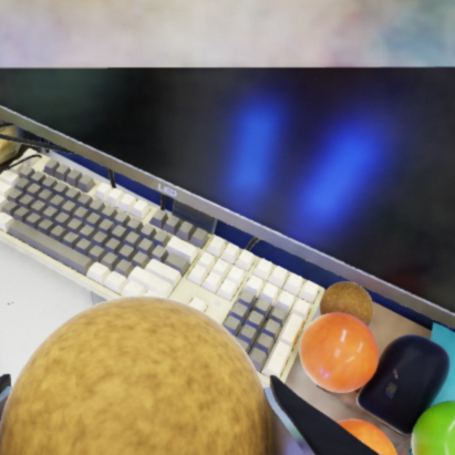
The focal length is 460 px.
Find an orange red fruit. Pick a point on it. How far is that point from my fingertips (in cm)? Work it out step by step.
Where the fingertips would meet: pixel (142, 382), depth ≈ 11.6 cm
Orange red fruit: pixel (328, 354), depth ≈ 43.8 cm
Ahead = object depth - fingertip depth = 43.8 - 11.6 = 32.2 cm
Right of the fingertips ≈ 14.5 cm
Down from the fingertips ≈ 8.5 cm
Straight-line distance = sqrt(ahead^2 + right^2 + down^2) = sqrt(32.2^2 + 14.5^2 + 8.5^2) = 36.3 cm
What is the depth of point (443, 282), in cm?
36.7
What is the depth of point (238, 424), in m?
0.094
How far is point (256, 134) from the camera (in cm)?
36.4
